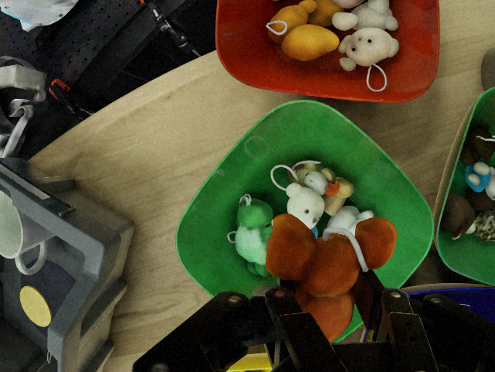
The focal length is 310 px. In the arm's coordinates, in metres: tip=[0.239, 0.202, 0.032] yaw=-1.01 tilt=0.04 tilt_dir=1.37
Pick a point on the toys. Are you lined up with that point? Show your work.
Toys: at (378, 40)
Where the gripper would land: (307, 225)
Offset right in the picture ≈ 0.059 m
Offset up in the picture ≈ 0.184 m
Picture right, in the arm's axes = (cos(yaw), sin(yaw)) = (cos(-1.01), sin(-1.01)) = (0.532, -0.847)
Picture up, in the arm's axes = (-sin(yaw), cos(yaw)) = (0.847, 0.532)
Move = offset right × picture right + offset up × picture up = 0.059 × (0.532, -0.847) + 0.184 × (0.847, 0.532) = (0.187, 0.048) m
Target = tip + move = (0.239, 0.202) + (0.187, 0.048) = (0.426, 0.250) m
Length of the move = √(0.187² + 0.048²) = 0.193 m
Lined up (within 0.02 m)? 0.193 ≥ 0.02, so no
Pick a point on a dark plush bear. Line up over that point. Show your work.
Dark plush bear: at (471, 147)
Where the gripper would land: (307, 225)
Offset right in the picture ≈ 0.179 m
Offset up in the picture ≈ 0.092 m
Picture right, in the arm's axes = (cos(yaw), sin(yaw)) = (cos(-1.01), sin(-1.01)) = (0.532, -0.847)
Picture up, in the arm's axes = (-sin(yaw), cos(yaw)) = (0.847, 0.532)
Move = offset right × picture right + offset up × picture up = 0.179 × (0.532, -0.847) + 0.092 × (0.847, 0.532) = (0.173, -0.103) m
Target = tip + move = (0.239, 0.202) + (0.173, -0.103) = (0.412, 0.099) m
Length of the move = √(0.173² + (-0.103)²) = 0.201 m
Lined up before the move (within 0.02 m)? 0.201 ≥ 0.02, so no
